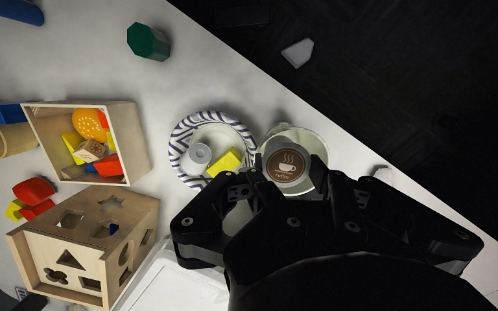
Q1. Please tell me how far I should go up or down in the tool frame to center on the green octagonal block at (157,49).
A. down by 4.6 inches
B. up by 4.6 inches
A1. B.

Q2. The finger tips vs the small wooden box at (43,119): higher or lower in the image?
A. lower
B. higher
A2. A.

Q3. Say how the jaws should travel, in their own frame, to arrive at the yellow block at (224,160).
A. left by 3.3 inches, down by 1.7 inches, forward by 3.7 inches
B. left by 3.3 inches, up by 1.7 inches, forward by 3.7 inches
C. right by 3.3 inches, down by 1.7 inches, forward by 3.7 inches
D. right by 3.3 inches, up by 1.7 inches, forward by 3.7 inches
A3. A.

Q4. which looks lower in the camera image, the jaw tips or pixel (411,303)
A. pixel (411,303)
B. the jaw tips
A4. A.

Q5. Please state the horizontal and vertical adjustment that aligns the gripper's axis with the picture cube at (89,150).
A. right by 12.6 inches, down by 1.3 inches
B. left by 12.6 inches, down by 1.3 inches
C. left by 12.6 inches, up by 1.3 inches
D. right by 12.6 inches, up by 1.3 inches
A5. B.

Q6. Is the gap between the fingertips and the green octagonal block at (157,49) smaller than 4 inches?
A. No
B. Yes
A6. A.

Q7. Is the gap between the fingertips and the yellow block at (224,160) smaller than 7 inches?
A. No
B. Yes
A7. B.

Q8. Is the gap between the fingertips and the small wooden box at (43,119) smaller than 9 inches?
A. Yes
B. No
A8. B.

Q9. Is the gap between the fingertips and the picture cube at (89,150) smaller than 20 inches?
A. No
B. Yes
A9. B.

